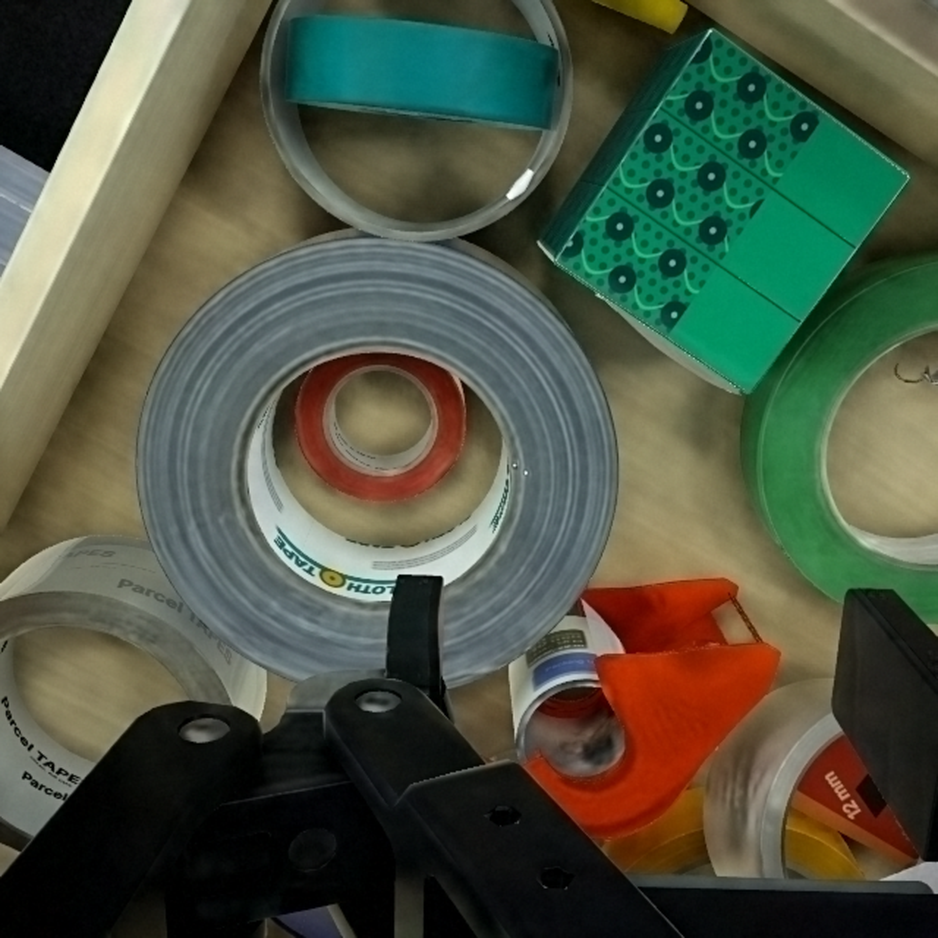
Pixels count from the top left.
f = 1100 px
1. teleop check: sideways distance from claw to the teal tape roll at pixel [462, 93] in cm?
Close to 2.8 cm left.
2. What's the along-axis gap between the gripper tips and the small red tape roll at pixel [321, 424] in cm?
17.4 cm ahead.
3. My fingers vs the point at [906, 9]: how far apart, left to right in cm?
It comes to 7.4 cm right.
4. Tell me the horizontal and vertical moves to align the end effector with the point at [865, 287]. Answer in cm.
Just 9.2 cm right and 3.0 cm up.
